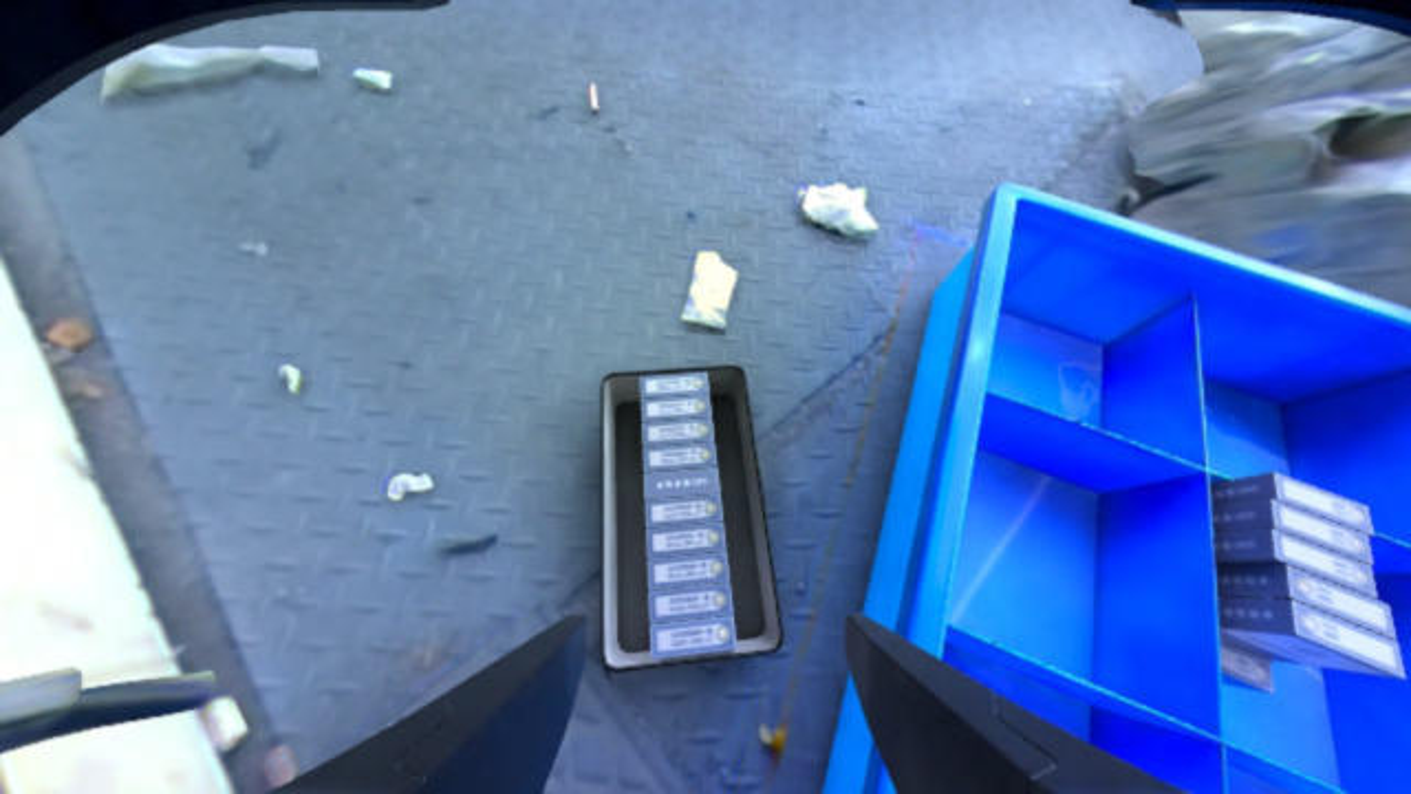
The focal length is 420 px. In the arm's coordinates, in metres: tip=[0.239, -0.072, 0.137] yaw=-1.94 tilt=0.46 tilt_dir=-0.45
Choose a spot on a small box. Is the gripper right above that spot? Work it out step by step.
Small box: pixel (702, 603)
Spot straight below the gripper: (699, 603)
Error right in the picture: about 0.002 m
Error up in the picture: about 0.001 m
Picture right, in the arm's axes = (cos(yaw), sin(yaw)) = (cos(-1.94), sin(-1.94)) = (-0.361, -0.933)
Picture up, in the arm's axes = (-sin(yaw), cos(yaw)) = (0.933, -0.361)
Move = error right * picture right + error up * picture up = 0.002 * (-0.361, -0.933) + 0.001 * (0.933, -0.361) = (0.000, -0.002) m
Goal = tip + move = (0.239, -0.072) + (0.000, -0.002) = (0.239, -0.074) m
Distance to move = sqrt(0.000^2 + (-0.002)^2) = 0.002 m
Lined up (within 0.02 m)? 0.002 < 0.02, so yes
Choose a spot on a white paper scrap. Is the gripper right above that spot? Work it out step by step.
White paper scrap: pixel (702, 296)
Spot straight below the gripper: (699, 603)
Error right in the picture: about 0.002 m
Error up in the picture: about 0.235 m
Picture right, in the arm's axes = (cos(yaw), sin(yaw)) = (cos(-1.94), sin(-1.94)) = (-0.361, -0.933)
Picture up, in the arm's axes = (-sin(yaw), cos(yaw)) = (0.933, -0.361)
Move = error right * picture right + error up * picture up = 0.002 * (-0.361, -0.933) + 0.235 * (0.933, -0.361) = (0.219, -0.087) m
Goal = tip + move = (0.239, -0.072) + (0.219, -0.087) = (0.458, -0.159) m
Distance to move = sqrt(0.219^2 + (-0.087)^2) = 0.236 m
Lined up (within 0.02 m)? 0.236 >= 0.02, so no
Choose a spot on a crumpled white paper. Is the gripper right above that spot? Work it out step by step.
Crumpled white paper: pixel (834, 204)
Spot straight below the gripper: (699, 603)
Error right in the picture: about 0.123 m
Error up in the picture: about 0.327 m
Picture right, in the arm's axes = (cos(yaw), sin(yaw)) = (cos(-1.94), sin(-1.94)) = (-0.361, -0.933)
Picture up, in the arm's axes = (-sin(yaw), cos(yaw)) = (0.933, -0.361)
Move = error right * picture right + error up * picture up = 0.123 * (-0.361, -0.933) + 0.327 * (0.933, -0.361) = (0.261, -0.233) m
Goal = tip + move = (0.239, -0.072) + (0.261, -0.233) = (0.500, -0.305) m
Distance to move = sqrt(0.261^2 + (-0.233)^2) = 0.350 m
Lined up (within 0.02 m)? 0.350 >= 0.02, so no
